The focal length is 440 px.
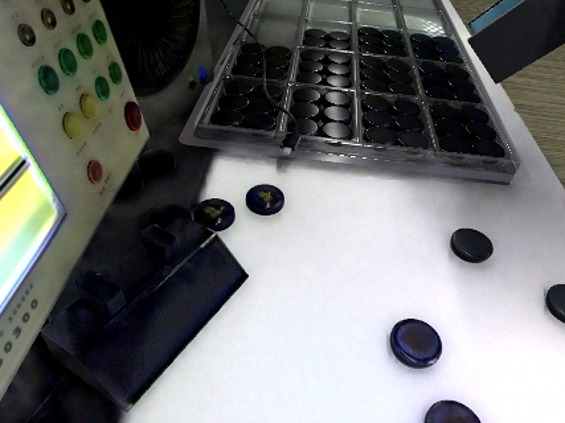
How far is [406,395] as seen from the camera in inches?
9.65

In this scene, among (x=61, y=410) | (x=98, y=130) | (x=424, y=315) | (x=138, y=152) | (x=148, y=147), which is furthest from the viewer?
(x=148, y=147)

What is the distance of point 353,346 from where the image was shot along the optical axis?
266 millimetres

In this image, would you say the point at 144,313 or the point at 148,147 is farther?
the point at 148,147

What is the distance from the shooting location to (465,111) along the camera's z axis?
17.39 inches

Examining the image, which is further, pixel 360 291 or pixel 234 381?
pixel 360 291

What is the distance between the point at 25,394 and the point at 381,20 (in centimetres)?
63.2

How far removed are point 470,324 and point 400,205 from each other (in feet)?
0.388

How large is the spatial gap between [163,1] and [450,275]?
0.321 metres

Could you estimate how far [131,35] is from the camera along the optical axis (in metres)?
0.355

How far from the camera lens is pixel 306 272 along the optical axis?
30.7 centimetres

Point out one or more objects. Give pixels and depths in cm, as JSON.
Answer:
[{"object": "dark angular block", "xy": [118, 350], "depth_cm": 23.4}]

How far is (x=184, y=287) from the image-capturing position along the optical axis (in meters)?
0.267

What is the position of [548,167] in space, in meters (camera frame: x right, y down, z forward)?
(0.264, -0.044, 0.420)

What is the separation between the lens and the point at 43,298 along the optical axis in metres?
0.209

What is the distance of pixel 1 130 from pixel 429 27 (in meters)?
0.618

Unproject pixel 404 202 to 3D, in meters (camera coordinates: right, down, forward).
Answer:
(0.104, -0.007, 0.368)

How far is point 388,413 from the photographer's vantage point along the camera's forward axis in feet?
0.779
